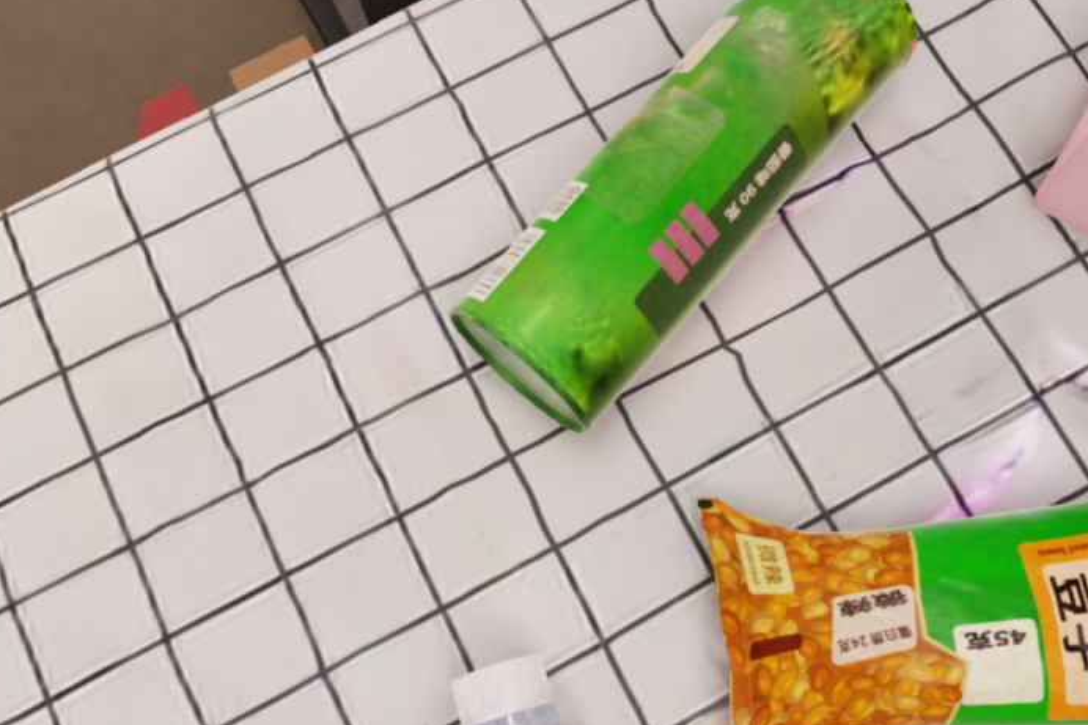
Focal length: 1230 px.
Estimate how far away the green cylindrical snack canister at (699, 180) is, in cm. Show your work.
Physical span ≈ 6.5 cm
Edges: (630, 116), (757, 234)
Span in pixels = √((757 − 630)² + (234 − 116)²) = 173 px
Distance = focal length × physical span ÷ span in pixels = 1230 × 6.5 ÷ 173 = 46.2 cm
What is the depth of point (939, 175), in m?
0.508
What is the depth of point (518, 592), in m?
0.459
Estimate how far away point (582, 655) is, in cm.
45.2
